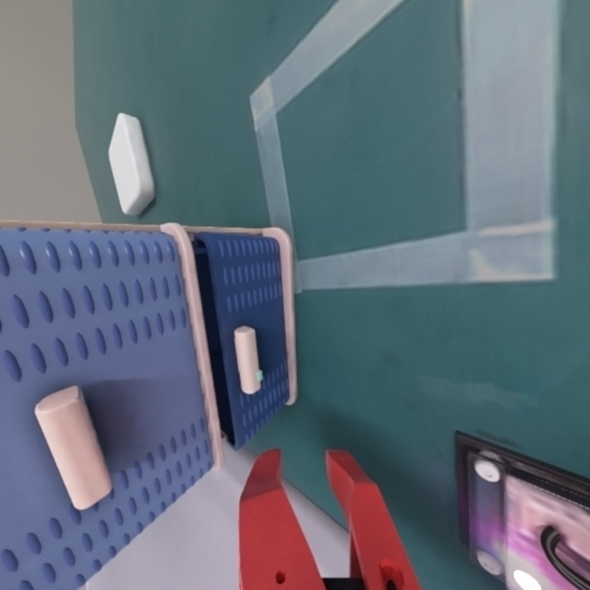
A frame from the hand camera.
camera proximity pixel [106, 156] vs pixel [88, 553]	pixel [88, 553]
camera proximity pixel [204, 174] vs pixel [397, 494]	pixel [397, 494]
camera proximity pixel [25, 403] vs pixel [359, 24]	pixel [25, 403]
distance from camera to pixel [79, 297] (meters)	0.06
